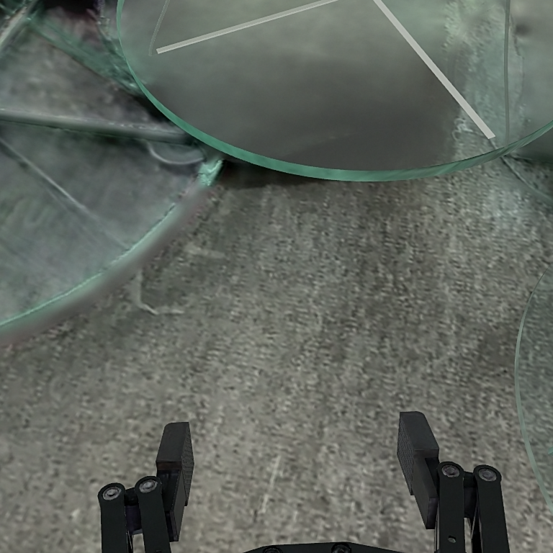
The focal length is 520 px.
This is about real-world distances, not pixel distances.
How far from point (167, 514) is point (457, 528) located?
7.6 cm

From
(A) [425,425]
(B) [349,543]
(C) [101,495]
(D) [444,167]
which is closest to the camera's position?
(B) [349,543]

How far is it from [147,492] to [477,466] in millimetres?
94

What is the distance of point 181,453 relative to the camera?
157 mm

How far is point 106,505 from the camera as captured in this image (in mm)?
140

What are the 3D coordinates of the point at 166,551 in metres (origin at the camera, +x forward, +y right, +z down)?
(0.126, -0.027, 0.067)

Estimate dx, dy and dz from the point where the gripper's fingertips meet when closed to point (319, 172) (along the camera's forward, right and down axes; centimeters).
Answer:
(11.3, 1.7, -11.2)

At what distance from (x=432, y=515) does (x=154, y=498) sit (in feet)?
0.253

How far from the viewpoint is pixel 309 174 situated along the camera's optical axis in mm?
288

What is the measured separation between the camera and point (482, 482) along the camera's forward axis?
142 millimetres

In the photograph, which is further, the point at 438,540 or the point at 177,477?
the point at 177,477

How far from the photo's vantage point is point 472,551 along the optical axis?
14.1 cm

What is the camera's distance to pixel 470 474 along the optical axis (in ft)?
0.489

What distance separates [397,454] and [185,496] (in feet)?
0.235

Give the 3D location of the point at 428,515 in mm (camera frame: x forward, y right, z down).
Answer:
(144, 42, 67)

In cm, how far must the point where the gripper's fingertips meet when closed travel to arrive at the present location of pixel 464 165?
18.9

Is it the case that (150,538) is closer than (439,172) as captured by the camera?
Yes

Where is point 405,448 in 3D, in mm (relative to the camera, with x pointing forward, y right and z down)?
(165, 41, 55)

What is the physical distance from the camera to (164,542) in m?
0.129

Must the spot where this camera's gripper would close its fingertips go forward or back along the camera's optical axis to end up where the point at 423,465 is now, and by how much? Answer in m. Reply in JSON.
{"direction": "back", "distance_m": 0.020}

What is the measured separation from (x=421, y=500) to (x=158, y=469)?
78 mm

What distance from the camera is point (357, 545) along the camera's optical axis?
0.400 feet

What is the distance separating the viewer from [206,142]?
11.96 inches

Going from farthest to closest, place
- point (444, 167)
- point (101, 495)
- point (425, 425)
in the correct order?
point (444, 167)
point (425, 425)
point (101, 495)

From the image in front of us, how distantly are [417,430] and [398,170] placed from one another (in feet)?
0.523

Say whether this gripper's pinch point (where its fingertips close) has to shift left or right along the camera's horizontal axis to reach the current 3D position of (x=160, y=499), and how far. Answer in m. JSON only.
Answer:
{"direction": "left", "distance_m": 0.038}

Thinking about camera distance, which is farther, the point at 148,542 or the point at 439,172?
the point at 439,172
